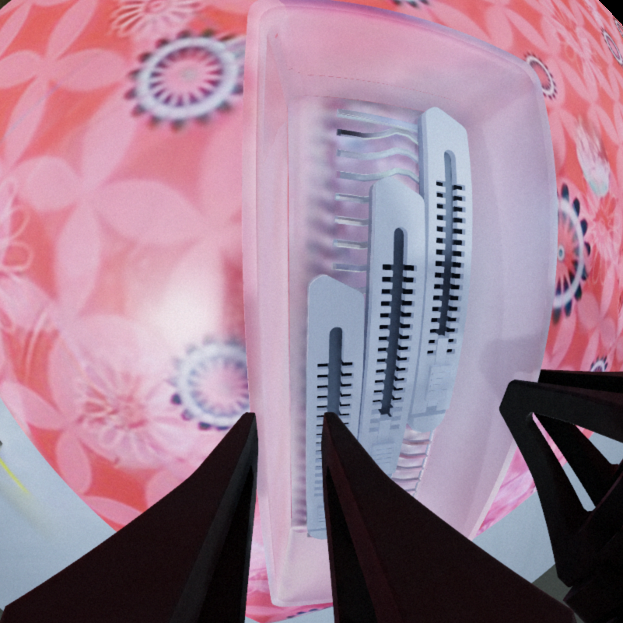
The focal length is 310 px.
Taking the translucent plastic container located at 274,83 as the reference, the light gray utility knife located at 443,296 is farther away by 4 cm.
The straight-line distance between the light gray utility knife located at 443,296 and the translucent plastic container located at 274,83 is 11 cm.
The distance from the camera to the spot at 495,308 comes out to 12 cm.
